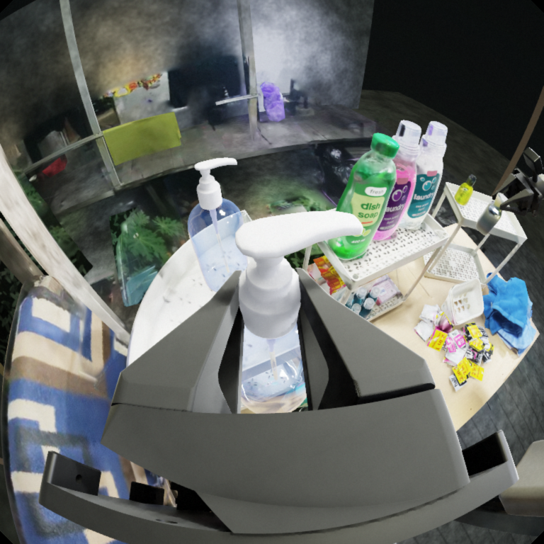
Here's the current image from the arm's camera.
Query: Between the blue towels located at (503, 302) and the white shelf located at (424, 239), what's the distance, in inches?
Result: 20.5 in
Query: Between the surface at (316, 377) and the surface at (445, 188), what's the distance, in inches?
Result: 32.1 in
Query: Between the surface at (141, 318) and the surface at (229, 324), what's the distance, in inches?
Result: 11.9 in
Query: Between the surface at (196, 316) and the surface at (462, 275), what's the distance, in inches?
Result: 39.1 in
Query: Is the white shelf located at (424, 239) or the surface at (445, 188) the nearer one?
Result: The white shelf located at (424, 239)
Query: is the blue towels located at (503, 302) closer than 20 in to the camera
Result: No
